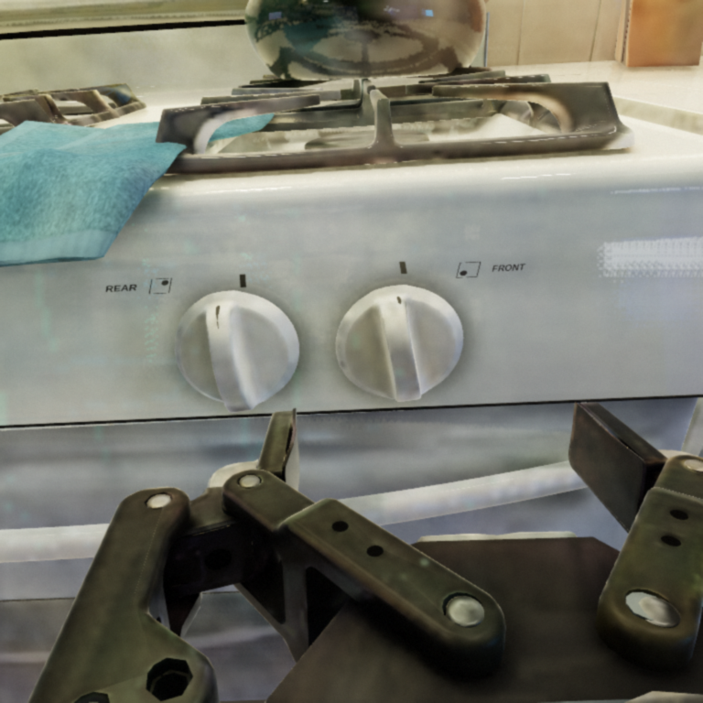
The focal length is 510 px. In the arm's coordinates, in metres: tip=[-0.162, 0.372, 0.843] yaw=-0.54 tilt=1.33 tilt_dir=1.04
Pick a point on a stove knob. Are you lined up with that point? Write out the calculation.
Stove knob: at (391, 324)
Going straight down, the gripper lands: below the picture
Offset right in the picture ~ -0.008 m
Offset up in the picture ~ 0.054 m
Picture right, in the arm's axes = (cos(yaw), sin(yaw)) = (cos(-0.54), sin(-0.54)) = (0.858, -0.514)
Picture up, in the arm's axes = (-sin(yaw), cos(yaw)) = (0.514, 0.858)
Move = offset right * picture right + offset up * picture up = -0.008 * (0.858, -0.514) + 0.054 * (0.514, 0.858) = (0.021, 0.050) m
New position = tip + move = (-0.162, 0.372) + (0.021, 0.050) = (-0.141, 0.422) m
Distance to move = sqrt(0.021**2 + 0.050**2) = 0.054 m
Lined up (within 0.02 m)? 0.054 >= 0.02, so no
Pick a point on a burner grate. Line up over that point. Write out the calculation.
Burner grate: at (543, 108)
Going straight down, the gripper lands: below the picture
Offset right in the picture ~ 0.117 m
Offset up in the picture ~ 0.248 m
Picture right, in the arm's axes = (cos(yaw), sin(yaw)) = (cos(-0.54), sin(-0.54)) = (0.858, -0.514)
Picture up, in the arm's axes = (-sin(yaw), cos(yaw)) = (0.514, 0.858)
Move = offset right * picture right + offset up * picture up = 0.117 * (0.858, -0.514) + 0.248 * (0.514, 0.858) = (0.228, 0.153) m
New position = tip + move = (-0.162, 0.372) + (0.228, 0.153) = (0.066, 0.525) m
Distance to move = sqrt(0.228**2 + 0.153**2) = 0.275 m
Already lined up (within 0.02 m)? 0.275 >= 0.02, so no
